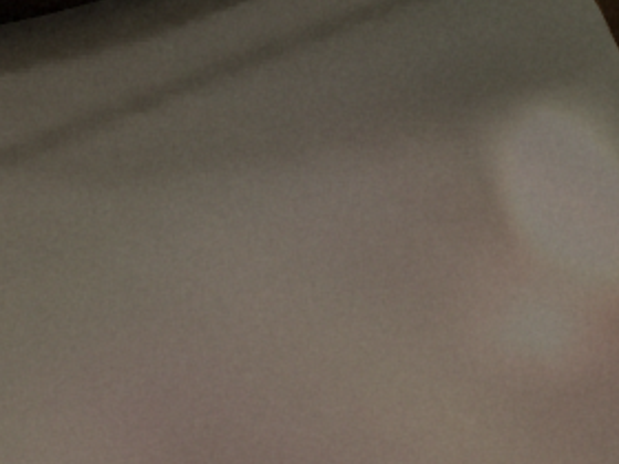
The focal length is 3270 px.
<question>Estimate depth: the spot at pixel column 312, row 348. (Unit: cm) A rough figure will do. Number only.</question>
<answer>70</answer>
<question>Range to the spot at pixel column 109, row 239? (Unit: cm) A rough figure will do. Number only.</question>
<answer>73</answer>
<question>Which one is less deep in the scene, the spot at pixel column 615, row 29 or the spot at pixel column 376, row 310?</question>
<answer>spot at pixel column 376, row 310</answer>
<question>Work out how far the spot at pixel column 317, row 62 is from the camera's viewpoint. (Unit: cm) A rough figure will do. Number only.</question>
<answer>77</answer>
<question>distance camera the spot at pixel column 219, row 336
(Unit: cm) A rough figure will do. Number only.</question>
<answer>71</answer>
